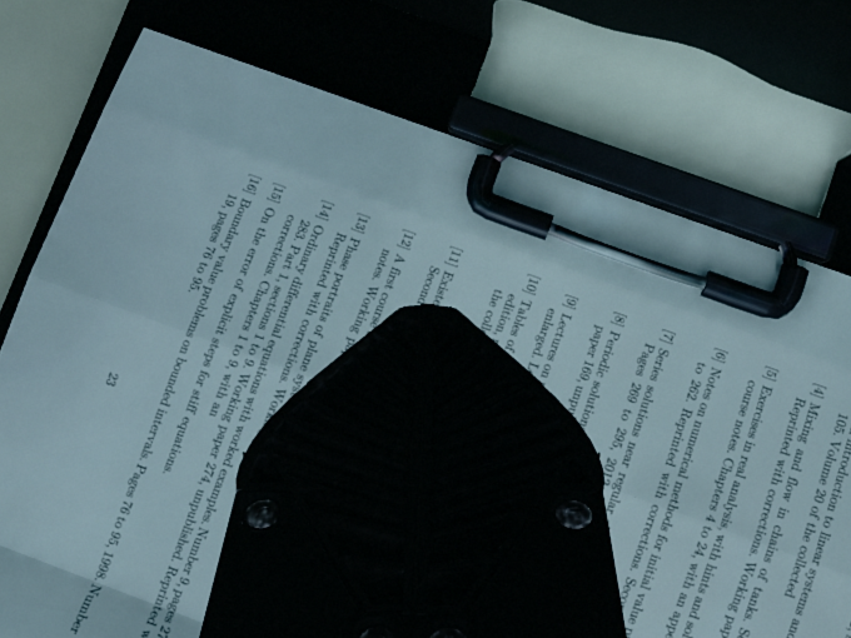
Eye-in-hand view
What's the sideways correction so the jaws line up with pixel (36, 294)?
a. 12.0 centimeters to the left
b. 12.0 centimeters to the right
a
How far forward along the approach axis does pixel (508, 116) sit relative to the gripper's fingertips?
a. 8.1 centimeters
b. 12.8 centimeters
b
Robot self-check: advance 5 centimeters in gripper direction; still short of pixel (36, 294)?
a. No
b. Yes
b
Need to know: does aligning with pixel (508, 116) require a leftward move of the jaws?
a. No
b. Yes
a
